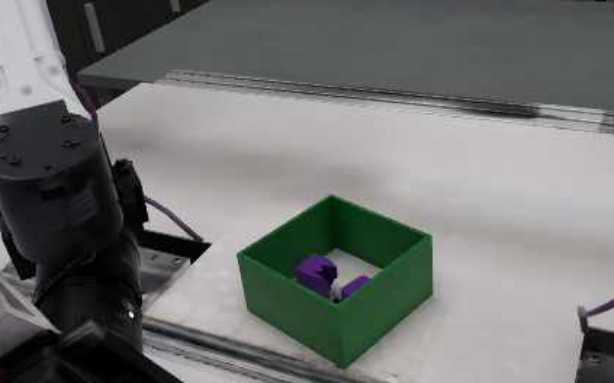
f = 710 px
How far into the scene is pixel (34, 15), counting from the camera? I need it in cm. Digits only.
45.6
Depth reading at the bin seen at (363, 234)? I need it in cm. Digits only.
72.5
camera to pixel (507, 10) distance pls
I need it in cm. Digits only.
151.0
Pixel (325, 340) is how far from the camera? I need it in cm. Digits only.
62.0
